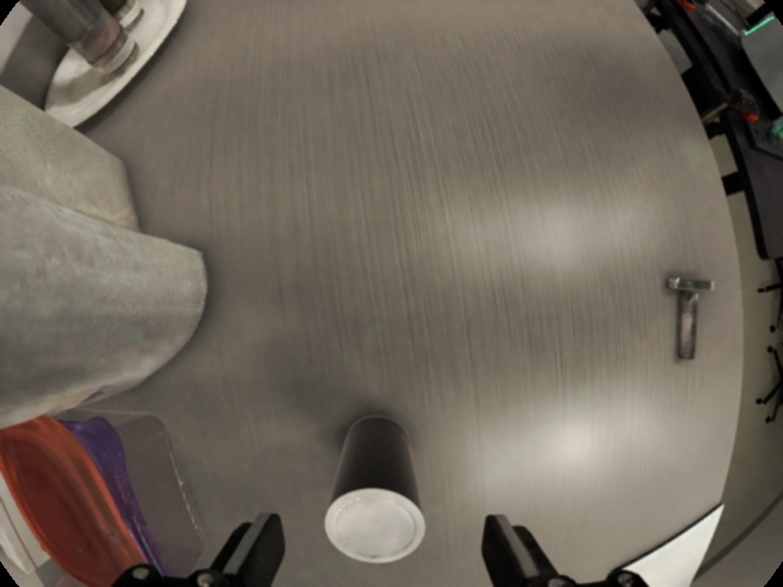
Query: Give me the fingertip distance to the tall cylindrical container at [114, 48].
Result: 42.6 centimeters
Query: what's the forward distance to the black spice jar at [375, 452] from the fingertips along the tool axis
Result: 3.5 centimeters
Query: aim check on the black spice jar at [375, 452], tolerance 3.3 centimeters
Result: yes
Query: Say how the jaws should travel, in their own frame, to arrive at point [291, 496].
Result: 6.8 centimeters to the left / 5.4 centimeters down / 9.0 centimeters forward
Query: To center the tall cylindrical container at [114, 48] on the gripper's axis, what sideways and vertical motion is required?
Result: 26.6 centimeters to the left / 32.7 centimeters up
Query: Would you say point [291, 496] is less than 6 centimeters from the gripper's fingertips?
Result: no
